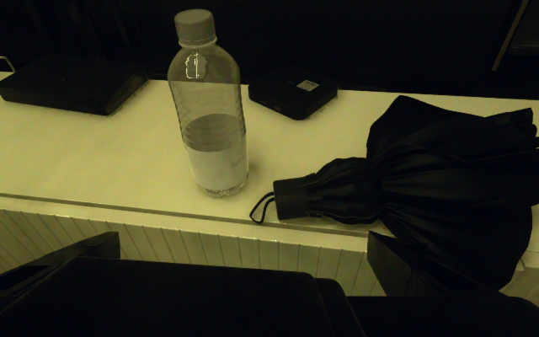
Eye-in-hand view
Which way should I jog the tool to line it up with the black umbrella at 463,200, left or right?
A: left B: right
B
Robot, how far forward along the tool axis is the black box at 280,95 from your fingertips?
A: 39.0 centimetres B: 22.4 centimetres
A
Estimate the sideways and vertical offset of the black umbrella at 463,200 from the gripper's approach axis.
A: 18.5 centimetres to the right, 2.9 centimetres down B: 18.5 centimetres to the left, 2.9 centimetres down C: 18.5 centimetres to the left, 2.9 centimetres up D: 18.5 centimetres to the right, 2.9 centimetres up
A
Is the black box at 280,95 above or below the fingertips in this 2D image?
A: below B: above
B
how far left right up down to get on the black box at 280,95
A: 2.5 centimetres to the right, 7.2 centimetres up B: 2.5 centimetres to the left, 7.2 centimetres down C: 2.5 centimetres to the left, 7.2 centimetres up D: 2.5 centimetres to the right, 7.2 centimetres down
A
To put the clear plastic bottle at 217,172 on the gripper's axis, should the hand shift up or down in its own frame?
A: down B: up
A
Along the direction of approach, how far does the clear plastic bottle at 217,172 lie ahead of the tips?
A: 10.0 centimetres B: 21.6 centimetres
B
